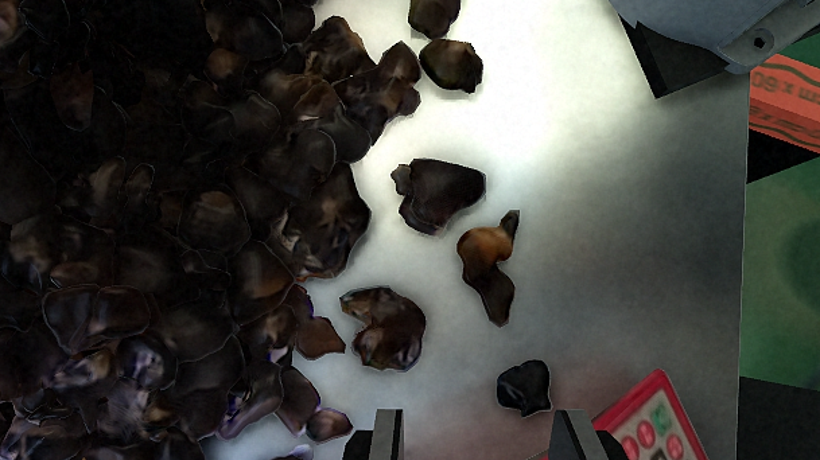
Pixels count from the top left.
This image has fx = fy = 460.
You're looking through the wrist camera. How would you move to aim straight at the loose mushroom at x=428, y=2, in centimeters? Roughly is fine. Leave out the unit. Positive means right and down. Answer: -1, -12
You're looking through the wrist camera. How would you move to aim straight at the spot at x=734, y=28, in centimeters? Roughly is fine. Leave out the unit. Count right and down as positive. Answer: +18, -11
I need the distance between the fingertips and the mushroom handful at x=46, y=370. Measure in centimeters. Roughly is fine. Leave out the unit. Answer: 25
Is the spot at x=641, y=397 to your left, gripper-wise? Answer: No.
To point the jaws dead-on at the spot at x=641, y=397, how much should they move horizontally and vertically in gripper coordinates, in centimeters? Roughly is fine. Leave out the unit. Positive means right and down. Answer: +11, +8
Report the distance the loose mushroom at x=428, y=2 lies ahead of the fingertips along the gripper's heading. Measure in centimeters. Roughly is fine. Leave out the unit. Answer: 28
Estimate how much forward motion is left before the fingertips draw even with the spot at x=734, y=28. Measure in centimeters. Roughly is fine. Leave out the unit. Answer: 25
